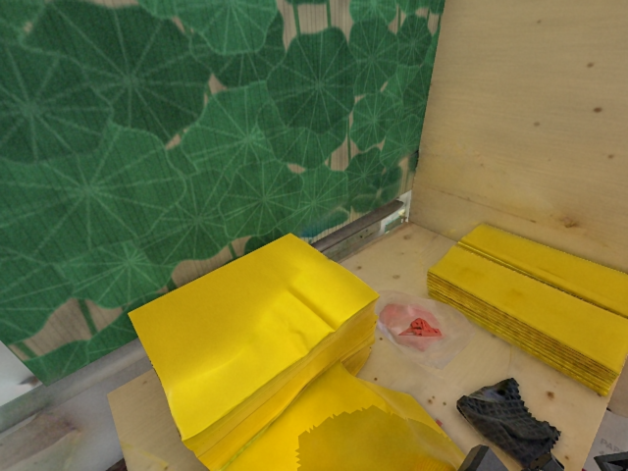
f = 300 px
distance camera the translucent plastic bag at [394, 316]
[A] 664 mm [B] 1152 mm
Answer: A
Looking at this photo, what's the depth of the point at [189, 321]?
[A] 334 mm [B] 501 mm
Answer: B
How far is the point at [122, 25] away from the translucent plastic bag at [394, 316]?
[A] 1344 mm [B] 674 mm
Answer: B
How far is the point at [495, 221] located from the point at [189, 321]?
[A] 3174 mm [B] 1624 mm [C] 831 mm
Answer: C
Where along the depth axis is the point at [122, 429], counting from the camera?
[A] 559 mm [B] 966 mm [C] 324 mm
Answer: A
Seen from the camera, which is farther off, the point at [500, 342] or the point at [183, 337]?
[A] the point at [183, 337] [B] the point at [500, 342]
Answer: B
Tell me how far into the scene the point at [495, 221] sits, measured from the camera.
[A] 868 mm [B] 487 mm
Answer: A
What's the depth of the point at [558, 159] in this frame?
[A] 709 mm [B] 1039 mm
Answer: A
